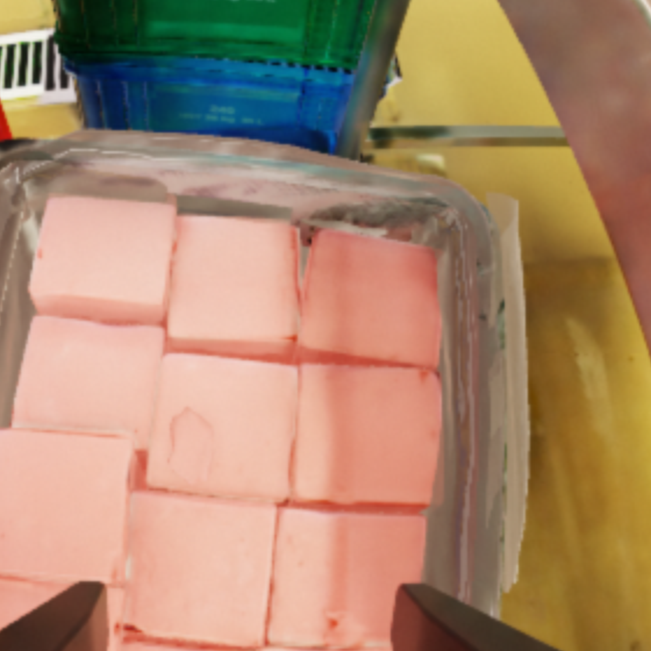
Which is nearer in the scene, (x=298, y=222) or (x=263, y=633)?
(x=263, y=633)

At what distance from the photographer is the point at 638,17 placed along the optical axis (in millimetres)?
296

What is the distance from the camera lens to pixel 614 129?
0.331 m

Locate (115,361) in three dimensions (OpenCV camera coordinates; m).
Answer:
(-0.135, 0.022, 0.445)

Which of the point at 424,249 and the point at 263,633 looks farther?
the point at 424,249

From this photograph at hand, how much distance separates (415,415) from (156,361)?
0.168 metres

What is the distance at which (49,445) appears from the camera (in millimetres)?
404

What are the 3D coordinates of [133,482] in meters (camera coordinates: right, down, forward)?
(-0.119, 0.098, 0.427)

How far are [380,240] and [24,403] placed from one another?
0.260m

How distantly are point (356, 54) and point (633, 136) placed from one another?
768mm

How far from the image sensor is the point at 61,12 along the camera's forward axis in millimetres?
912

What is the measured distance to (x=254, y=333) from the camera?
464mm

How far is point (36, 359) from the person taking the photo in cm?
43.6

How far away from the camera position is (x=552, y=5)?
36.2 cm

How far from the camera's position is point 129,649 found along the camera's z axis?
37.6cm

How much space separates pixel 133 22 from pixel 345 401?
2.451ft

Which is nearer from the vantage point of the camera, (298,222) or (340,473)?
(340,473)

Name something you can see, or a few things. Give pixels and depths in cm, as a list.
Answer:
- container [496,377]: 41.7 cm
- grey plastic bin [229,187]: 45.9 cm
